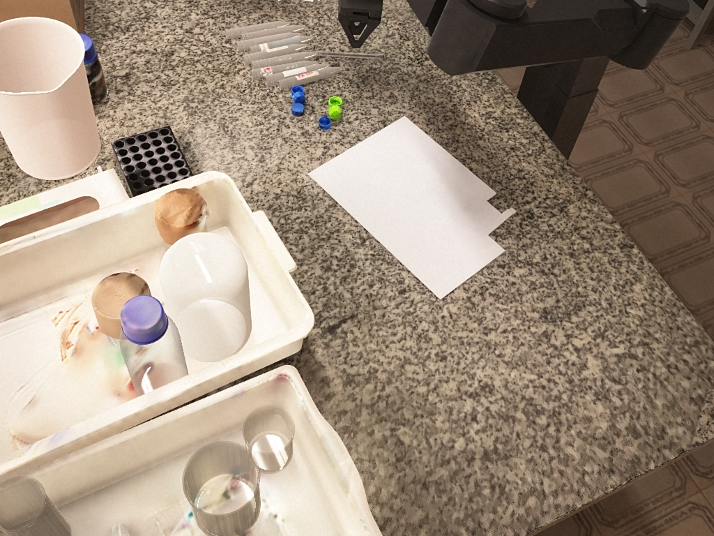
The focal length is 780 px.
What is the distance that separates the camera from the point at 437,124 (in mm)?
1294

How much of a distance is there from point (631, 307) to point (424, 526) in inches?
17.58

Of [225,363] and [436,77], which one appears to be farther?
[436,77]

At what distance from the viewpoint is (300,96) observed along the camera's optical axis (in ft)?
4.197

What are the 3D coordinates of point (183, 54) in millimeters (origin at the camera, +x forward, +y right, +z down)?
(1344, -299, -369)

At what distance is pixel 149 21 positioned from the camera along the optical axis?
1.385 m

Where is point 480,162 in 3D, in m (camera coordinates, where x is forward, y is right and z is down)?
(1.252, 0.198, -0.170)

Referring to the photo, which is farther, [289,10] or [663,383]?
[289,10]

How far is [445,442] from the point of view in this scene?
3.204ft

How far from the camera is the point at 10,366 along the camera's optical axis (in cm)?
98.5

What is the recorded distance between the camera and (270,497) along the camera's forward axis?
0.916 m

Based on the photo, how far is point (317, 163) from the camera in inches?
48.21

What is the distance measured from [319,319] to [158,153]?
377 millimetres

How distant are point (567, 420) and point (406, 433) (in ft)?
0.695

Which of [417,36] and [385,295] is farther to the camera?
[417,36]

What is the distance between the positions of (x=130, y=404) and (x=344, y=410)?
26.8 centimetres

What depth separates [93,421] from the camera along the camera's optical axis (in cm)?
86.0
